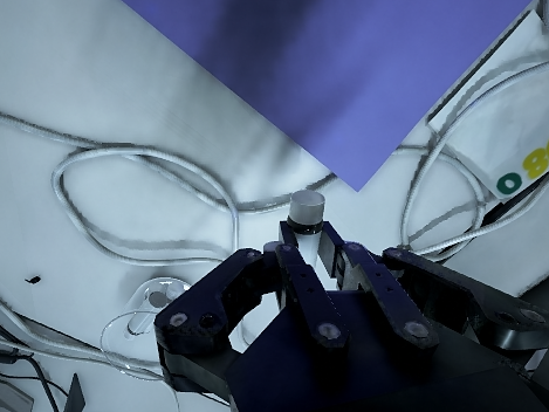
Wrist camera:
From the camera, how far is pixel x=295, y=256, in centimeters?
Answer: 11.5 cm
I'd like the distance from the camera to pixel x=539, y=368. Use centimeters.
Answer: 33.9 cm
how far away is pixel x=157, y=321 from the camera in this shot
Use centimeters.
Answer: 7.3 cm
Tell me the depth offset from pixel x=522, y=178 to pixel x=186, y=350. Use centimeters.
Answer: -23.5 cm
